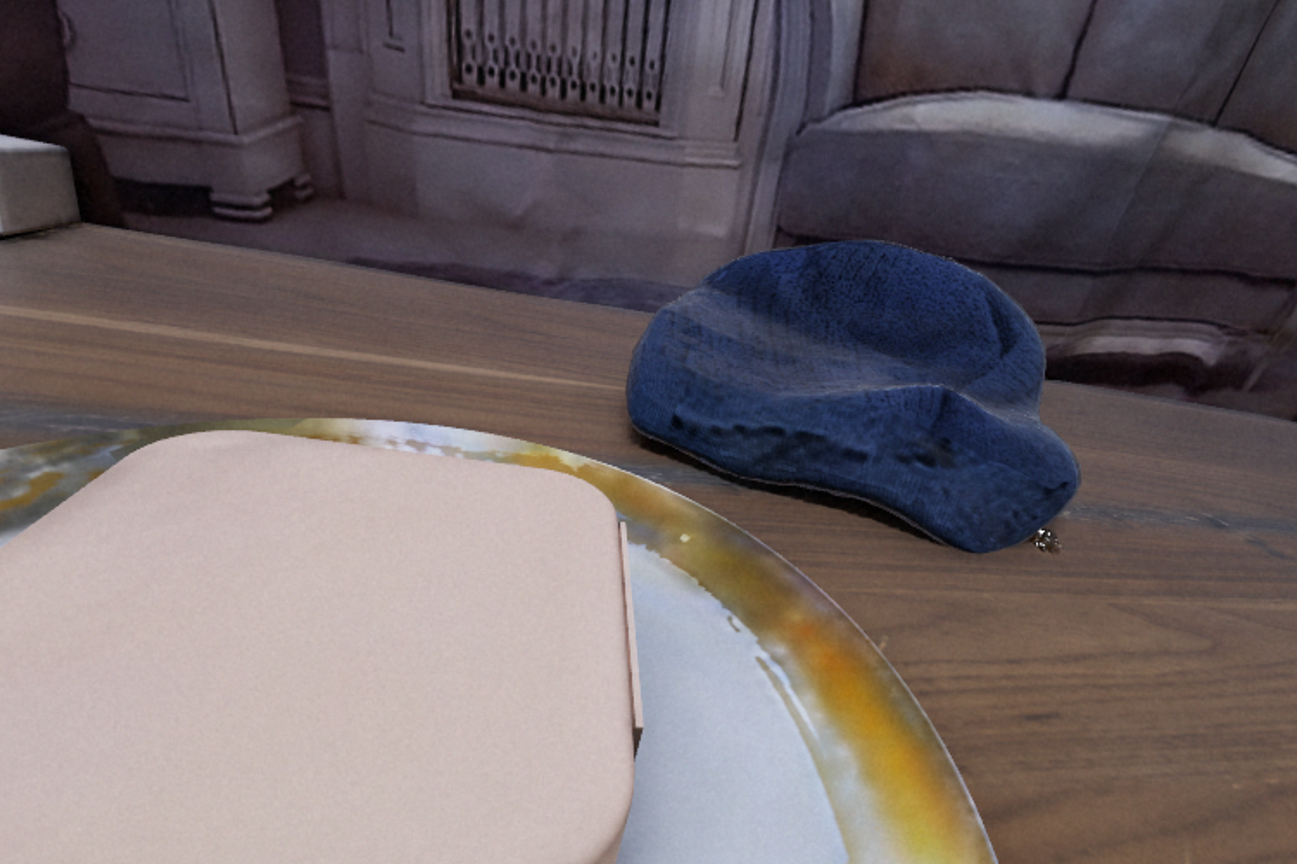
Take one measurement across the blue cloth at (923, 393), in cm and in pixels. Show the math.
Real size ~ 21.1 cm
Opposite edges: (663, 306), (1066, 442)
Apparent size = sqrt((1066 - 663)**2 + (442 - 306)**2) = 425 px
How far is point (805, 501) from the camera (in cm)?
28.8
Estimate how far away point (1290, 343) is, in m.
0.688
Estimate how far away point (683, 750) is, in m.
0.153
